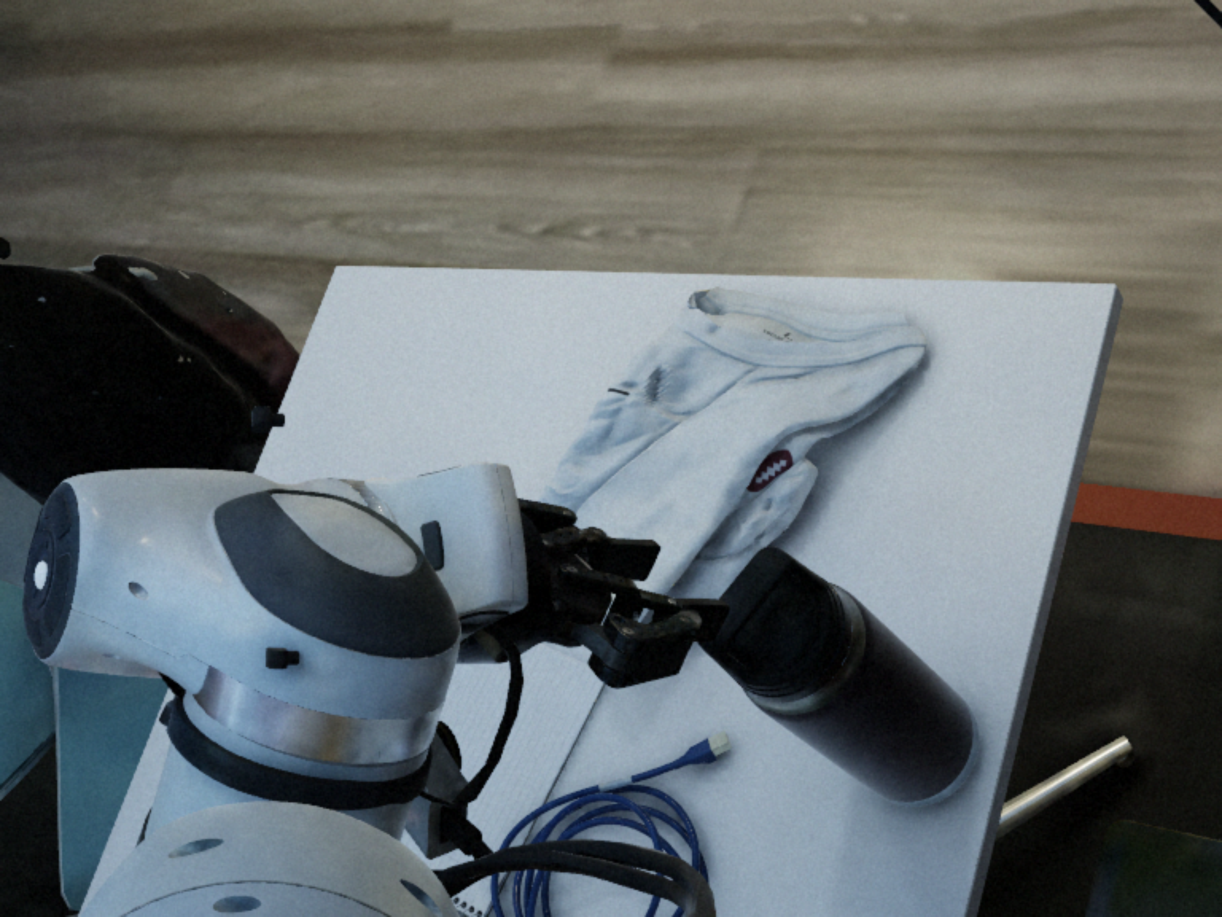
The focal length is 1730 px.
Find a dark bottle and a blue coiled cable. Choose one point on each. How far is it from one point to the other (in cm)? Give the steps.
Dark bottle: pixel (928, 741), depth: about 106.6 cm
Blue coiled cable: pixel (721, 741), depth: about 121.5 cm
Difference in the image plane: about 12.0 cm
Depth difference = 121.5 - 106.6 = 14.9 cm
Total distance = sqrt(difference in the image plane^2 + depth difference^2) = sqrt(12.0^2 + 14.9^2) = 19.1 cm
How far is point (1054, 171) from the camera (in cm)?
217.2
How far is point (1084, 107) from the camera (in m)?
2.190
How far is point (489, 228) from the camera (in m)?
2.643
